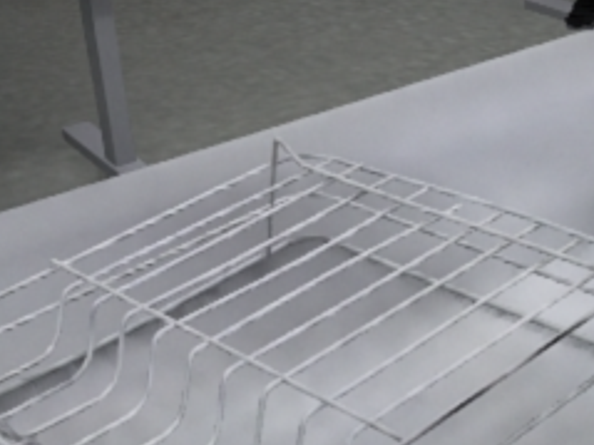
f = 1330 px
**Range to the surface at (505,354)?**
approx. 761 mm

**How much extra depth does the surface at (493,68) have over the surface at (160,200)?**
approx. 187 mm

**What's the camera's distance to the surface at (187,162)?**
approx. 1060 mm

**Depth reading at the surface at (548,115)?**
approx. 1075 mm

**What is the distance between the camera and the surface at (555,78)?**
approx. 1150 mm

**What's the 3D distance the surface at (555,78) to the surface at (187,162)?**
approx. 334 mm

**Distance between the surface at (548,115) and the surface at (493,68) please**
approx. 127 mm

